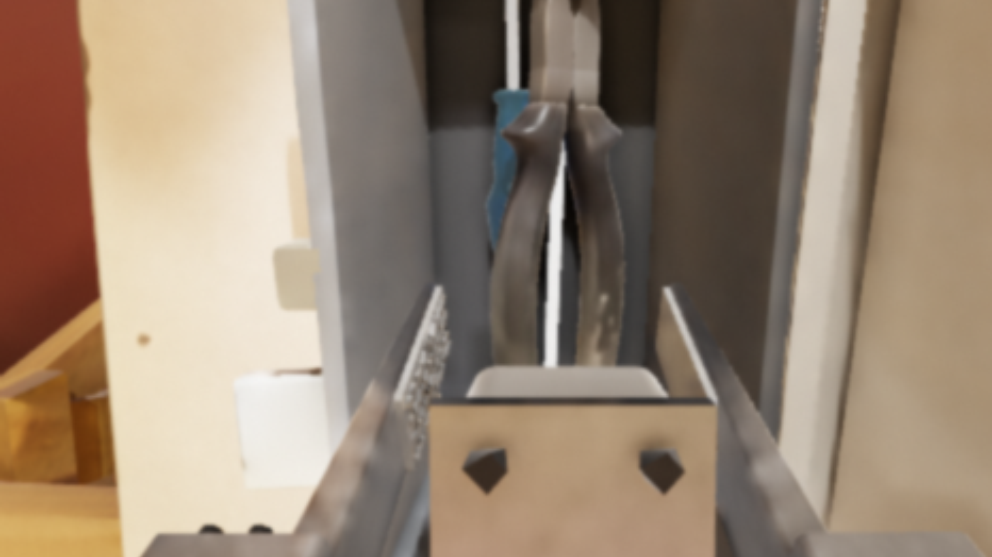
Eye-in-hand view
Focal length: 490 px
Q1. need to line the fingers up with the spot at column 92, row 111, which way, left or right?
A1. Left

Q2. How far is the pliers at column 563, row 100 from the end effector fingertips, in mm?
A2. Roughly 87 mm

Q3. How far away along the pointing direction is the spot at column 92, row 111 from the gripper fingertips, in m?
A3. Roughly 0.097 m

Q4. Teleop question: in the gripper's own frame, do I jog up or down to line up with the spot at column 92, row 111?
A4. Up

